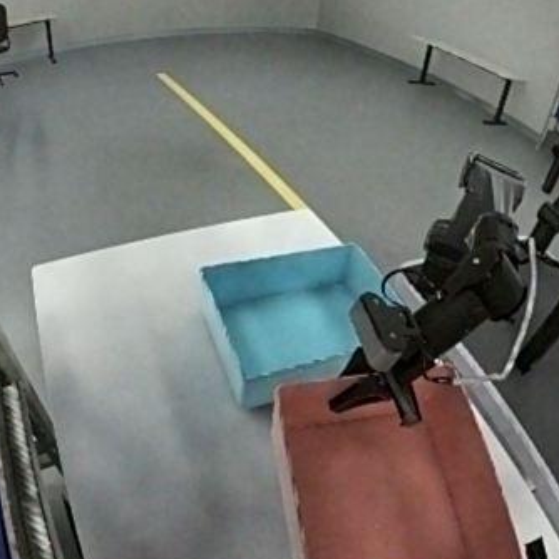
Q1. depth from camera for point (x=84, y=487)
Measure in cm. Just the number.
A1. 48.7

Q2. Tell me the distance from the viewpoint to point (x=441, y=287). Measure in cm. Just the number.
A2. 89.5

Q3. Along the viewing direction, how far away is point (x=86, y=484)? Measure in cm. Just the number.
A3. 49.1

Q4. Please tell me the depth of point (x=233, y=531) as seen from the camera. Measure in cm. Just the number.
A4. 48.7

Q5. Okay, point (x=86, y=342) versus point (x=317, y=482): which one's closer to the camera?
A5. point (x=317, y=482)

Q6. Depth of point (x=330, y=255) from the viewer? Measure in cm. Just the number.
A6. 81.6

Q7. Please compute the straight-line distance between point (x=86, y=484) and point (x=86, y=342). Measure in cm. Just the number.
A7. 26.4

